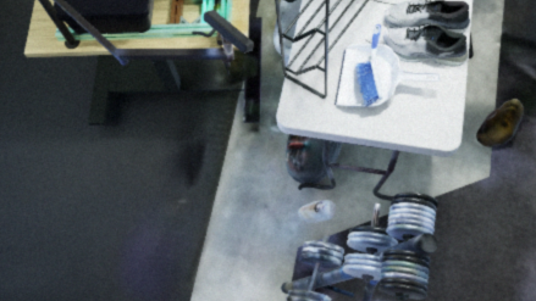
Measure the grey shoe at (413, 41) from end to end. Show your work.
True size ≈ 27.7 cm
Opposite edges: (383, 38), (467, 47)
Apparent size = √((467 - 383)² + (47 - 38)²) = 84 px
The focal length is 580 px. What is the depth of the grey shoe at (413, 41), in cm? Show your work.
Depth = focal length × true size / apparent size = 580 × 27.7 / 84 = 191.3 cm
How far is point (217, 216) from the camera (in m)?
2.804
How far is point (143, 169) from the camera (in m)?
2.930
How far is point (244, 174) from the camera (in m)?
2.870
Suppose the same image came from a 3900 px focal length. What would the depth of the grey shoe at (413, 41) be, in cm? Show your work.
Depth = focal length × true size / apparent size = 3900 × 27.7 / 84 = 1286.1 cm
